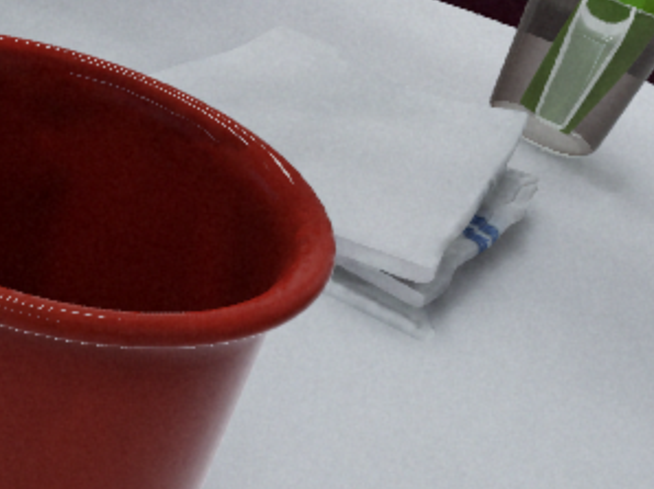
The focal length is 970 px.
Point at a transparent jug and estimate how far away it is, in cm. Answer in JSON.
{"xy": [600, 58], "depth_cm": 46.4}
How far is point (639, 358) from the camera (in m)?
0.364
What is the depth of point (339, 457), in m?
0.253
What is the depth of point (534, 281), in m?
0.387
